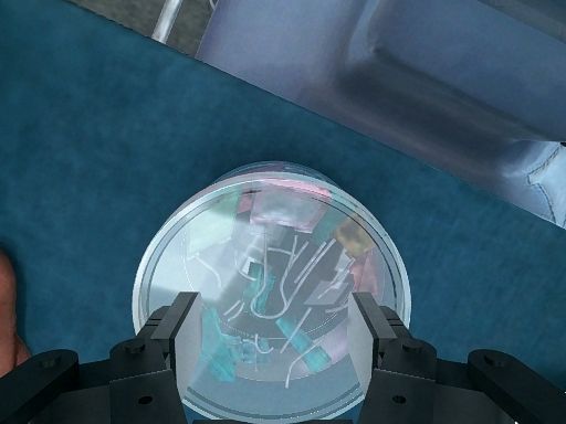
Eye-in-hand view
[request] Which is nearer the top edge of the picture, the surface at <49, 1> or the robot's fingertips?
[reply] the surface at <49, 1>
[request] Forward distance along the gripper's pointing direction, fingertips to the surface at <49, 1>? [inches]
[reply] 3.2
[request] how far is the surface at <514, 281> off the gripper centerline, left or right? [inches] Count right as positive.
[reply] 5.1
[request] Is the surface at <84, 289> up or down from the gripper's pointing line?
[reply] down
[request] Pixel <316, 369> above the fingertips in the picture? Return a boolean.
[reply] false
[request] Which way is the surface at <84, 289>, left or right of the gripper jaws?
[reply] left
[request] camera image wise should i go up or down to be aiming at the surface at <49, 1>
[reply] up
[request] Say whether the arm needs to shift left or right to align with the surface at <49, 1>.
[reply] left
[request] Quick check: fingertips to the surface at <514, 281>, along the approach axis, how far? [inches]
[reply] 3.2
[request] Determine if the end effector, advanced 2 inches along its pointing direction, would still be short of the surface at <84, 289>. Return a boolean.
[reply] true
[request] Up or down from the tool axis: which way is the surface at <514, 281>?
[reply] down
